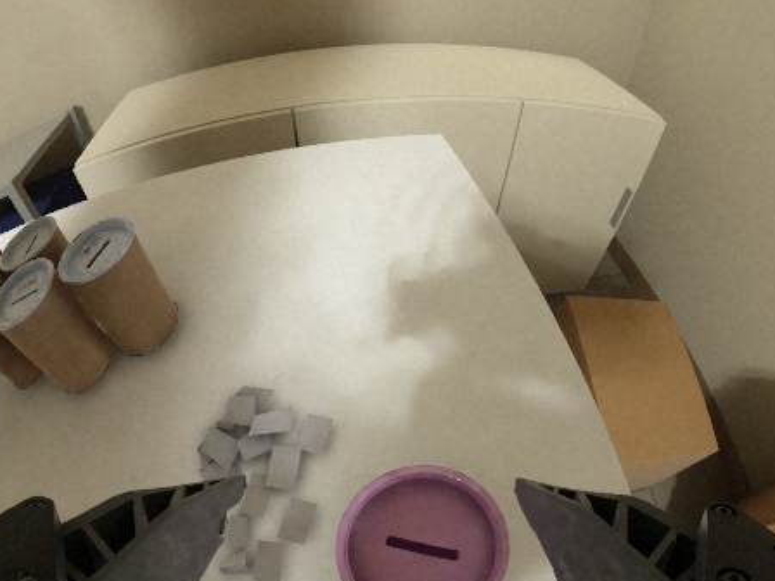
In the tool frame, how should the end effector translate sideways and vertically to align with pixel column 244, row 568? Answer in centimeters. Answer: 8.9 cm left, 11.8 cm down
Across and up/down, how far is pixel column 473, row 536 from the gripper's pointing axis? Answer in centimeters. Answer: 4.0 cm right, 4.5 cm down
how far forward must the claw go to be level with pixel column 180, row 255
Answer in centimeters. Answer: 29.0 cm
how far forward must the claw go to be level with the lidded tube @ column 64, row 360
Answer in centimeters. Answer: 14.9 cm
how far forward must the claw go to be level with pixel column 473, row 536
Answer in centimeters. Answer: 3.7 cm
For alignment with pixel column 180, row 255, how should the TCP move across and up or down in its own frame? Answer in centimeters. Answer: 21.8 cm left, 10.6 cm up
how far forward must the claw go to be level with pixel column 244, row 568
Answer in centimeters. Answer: 9.9 cm
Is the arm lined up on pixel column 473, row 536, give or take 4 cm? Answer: nope
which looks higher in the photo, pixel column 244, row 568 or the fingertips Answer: the fingertips
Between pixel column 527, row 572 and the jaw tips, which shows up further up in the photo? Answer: the jaw tips
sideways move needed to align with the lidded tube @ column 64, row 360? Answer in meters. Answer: 0.263 m left
